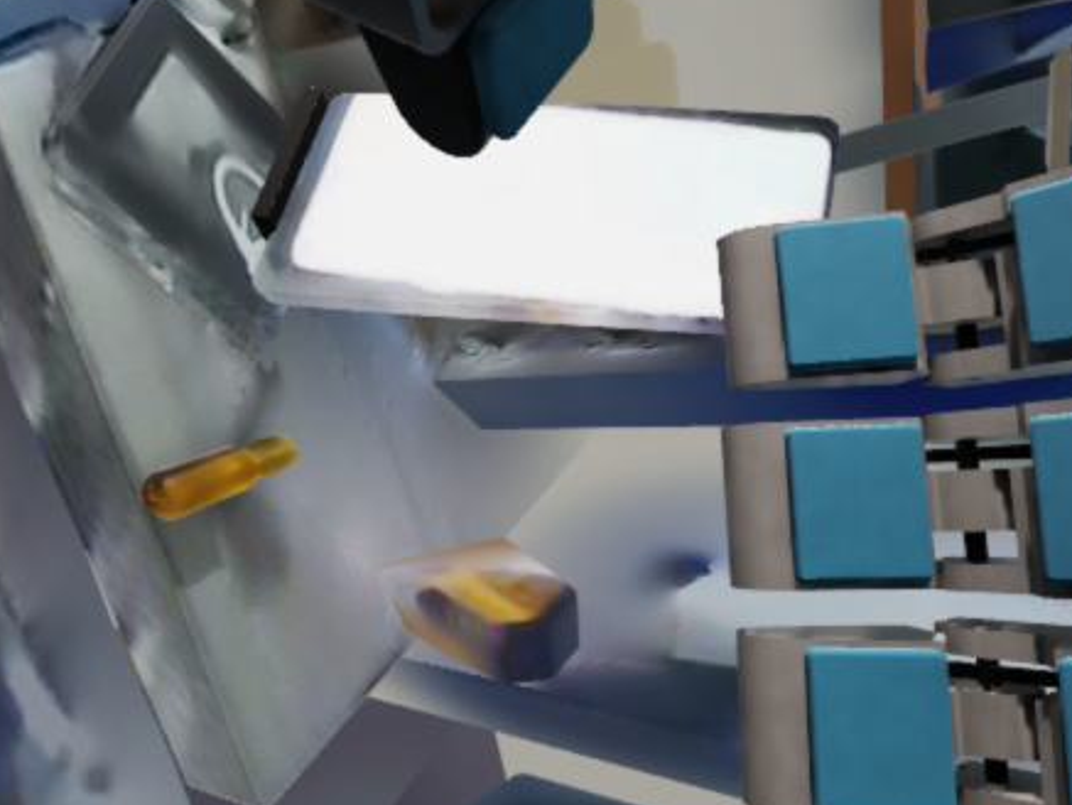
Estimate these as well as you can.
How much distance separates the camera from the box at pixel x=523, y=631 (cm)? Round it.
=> Approximately 32 centimetres.
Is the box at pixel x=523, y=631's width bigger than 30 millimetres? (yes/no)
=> Yes.
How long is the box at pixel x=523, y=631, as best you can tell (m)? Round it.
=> Approximately 0.08 metres.
